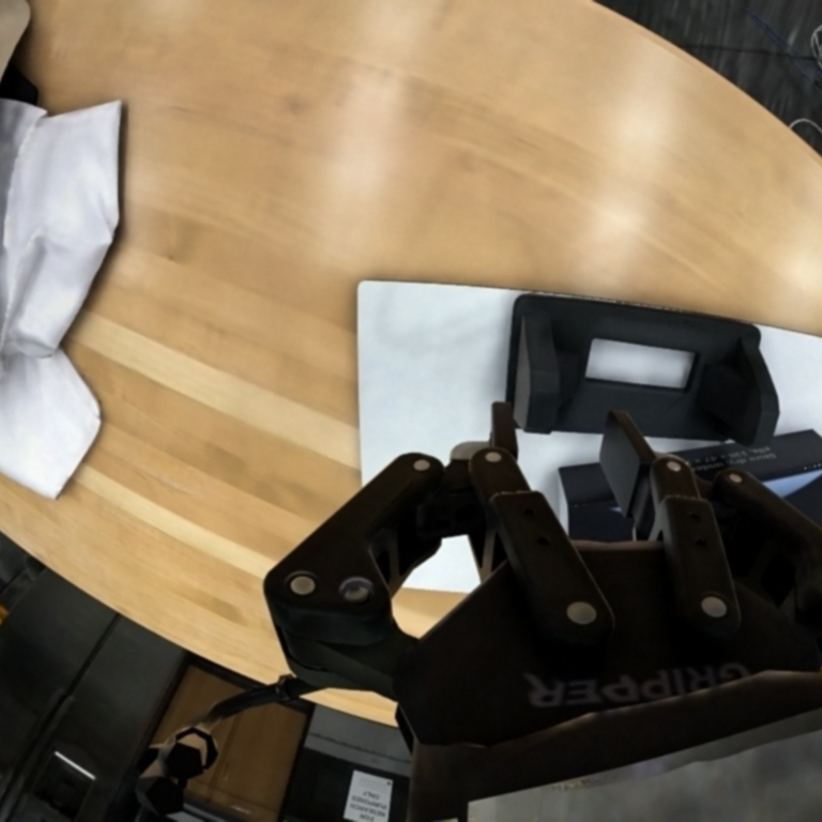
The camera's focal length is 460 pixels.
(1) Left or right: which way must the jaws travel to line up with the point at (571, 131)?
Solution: Hmm, right.
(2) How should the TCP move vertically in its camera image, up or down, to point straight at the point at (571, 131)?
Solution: Camera frame says up.
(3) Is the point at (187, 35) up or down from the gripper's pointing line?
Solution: It's up in the gripper's frame.
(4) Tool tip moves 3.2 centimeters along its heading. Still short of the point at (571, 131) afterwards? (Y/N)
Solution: Y
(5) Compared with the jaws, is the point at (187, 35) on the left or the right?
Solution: It's left for the point at (187, 35).
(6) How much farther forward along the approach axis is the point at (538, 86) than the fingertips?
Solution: 7.5 centimeters from the fingertips.
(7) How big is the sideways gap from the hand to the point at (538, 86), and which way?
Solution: 0.2 centimeters to the left or so.
